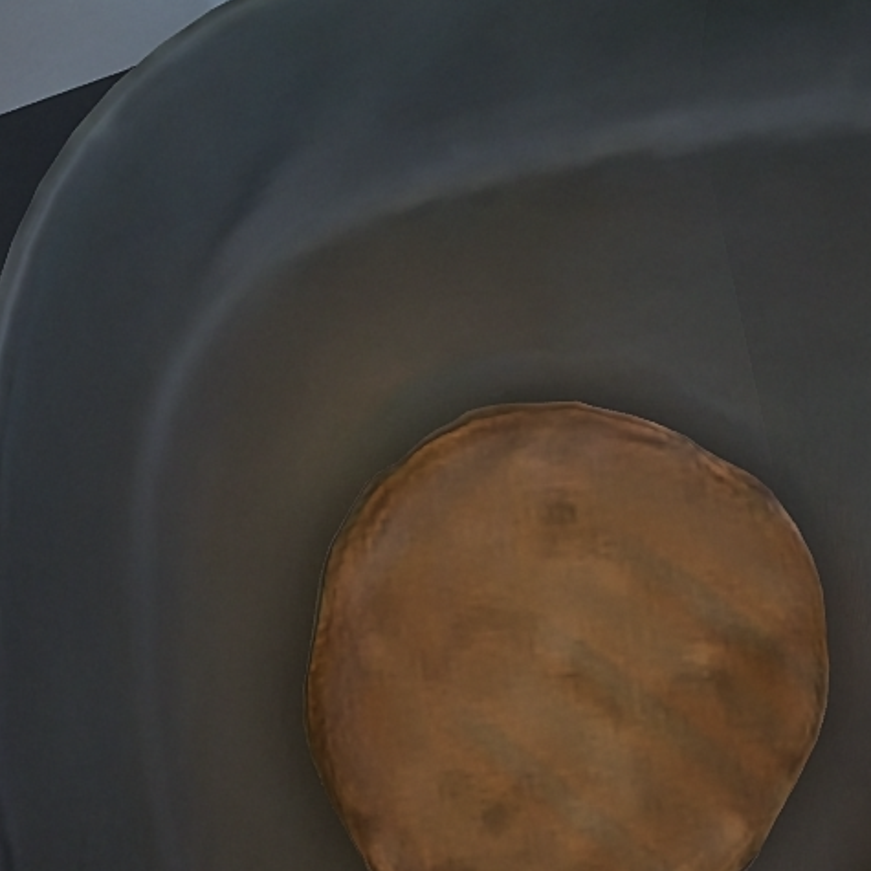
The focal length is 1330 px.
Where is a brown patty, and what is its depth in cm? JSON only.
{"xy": [640, 651], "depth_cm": 19.8}
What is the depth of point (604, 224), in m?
0.227
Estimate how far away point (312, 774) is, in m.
0.213
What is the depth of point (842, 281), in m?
0.220
